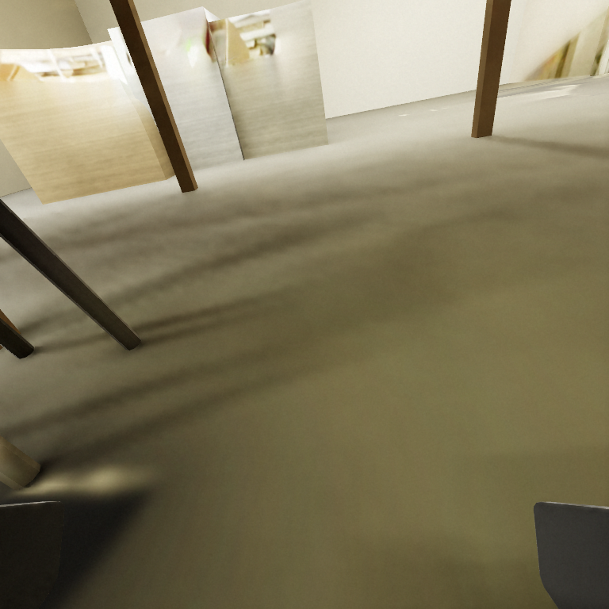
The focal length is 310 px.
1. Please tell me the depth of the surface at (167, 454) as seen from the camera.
Approximately 27cm.
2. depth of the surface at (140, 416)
It's about 32cm away.
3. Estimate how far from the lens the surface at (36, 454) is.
Approximately 30cm.
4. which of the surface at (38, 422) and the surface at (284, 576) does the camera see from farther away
the surface at (38, 422)
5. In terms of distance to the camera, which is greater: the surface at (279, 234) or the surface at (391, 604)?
the surface at (279, 234)
